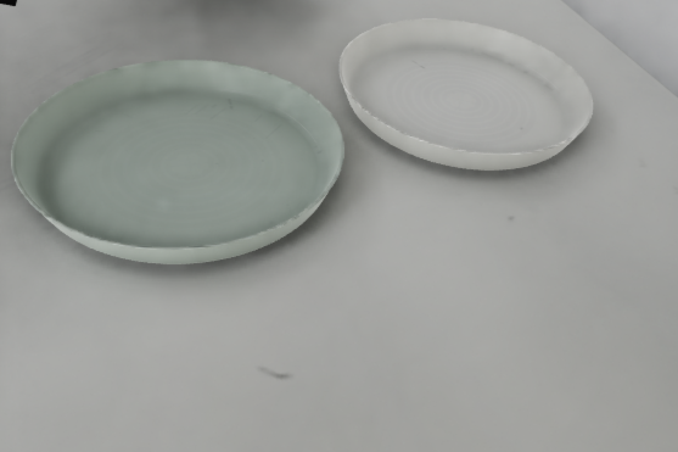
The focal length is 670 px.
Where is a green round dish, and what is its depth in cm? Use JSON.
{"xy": [160, 122], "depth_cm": 43.1}
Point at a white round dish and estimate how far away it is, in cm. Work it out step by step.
Location: (402, 85)
Edge pixels: (338, 69), (590, 120)
Size in the image = √((590 - 338)² + (120 - 69)²) = 257 px
Real size ≈ 18.5 cm
Depth = focal length × real size / size in the image = 670 × 18.5 / 257 = 48.2 cm
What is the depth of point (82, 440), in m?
0.275
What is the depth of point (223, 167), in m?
0.405
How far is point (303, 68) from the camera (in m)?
0.509
